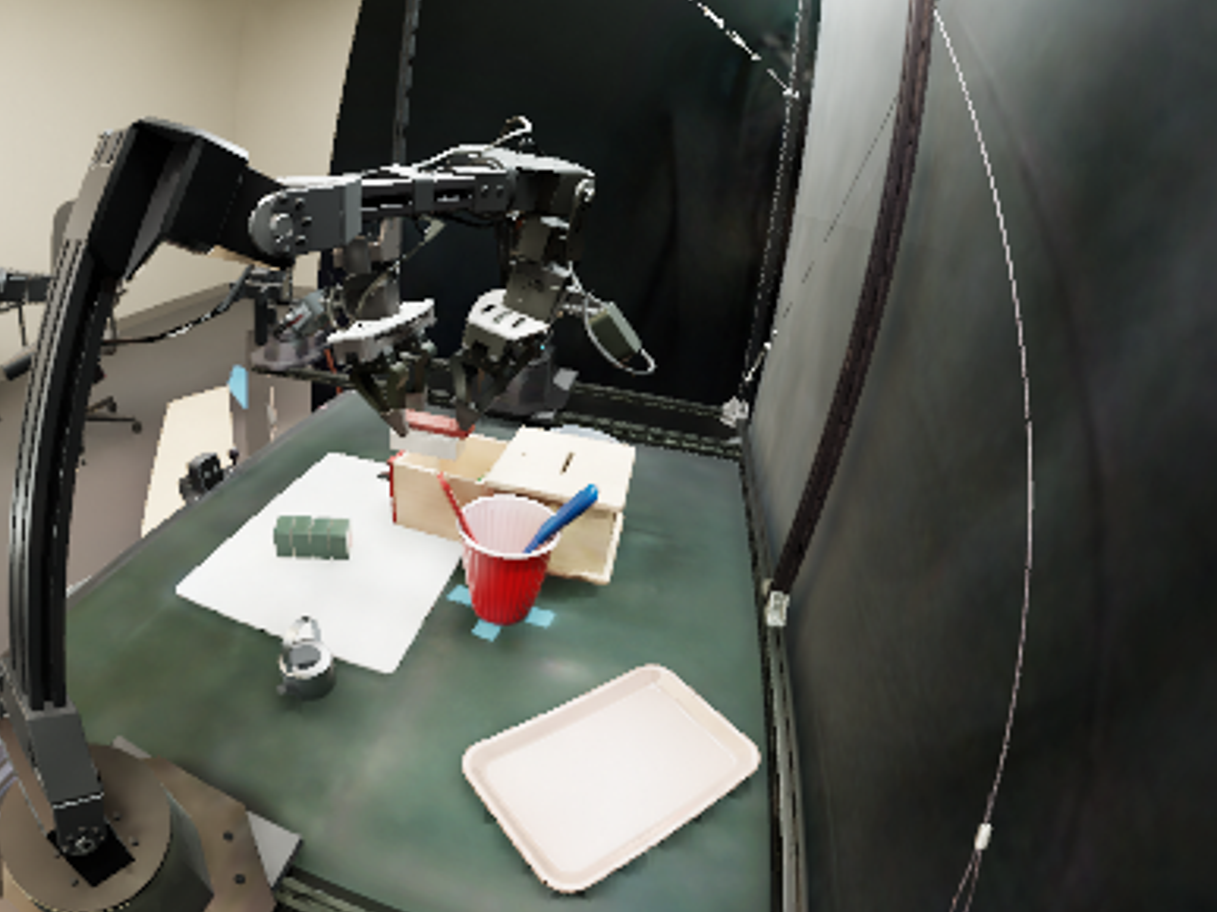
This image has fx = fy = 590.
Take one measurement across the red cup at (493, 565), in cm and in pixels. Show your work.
Actual size ~ 12.7 cm
Edges: (475, 613), (520, 497)
Apparent size = sqrt((520 - 475)**2 + (613 - 497)**2) = 124 px
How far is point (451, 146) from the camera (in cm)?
109.0
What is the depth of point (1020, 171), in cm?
26.6
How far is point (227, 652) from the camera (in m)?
0.48
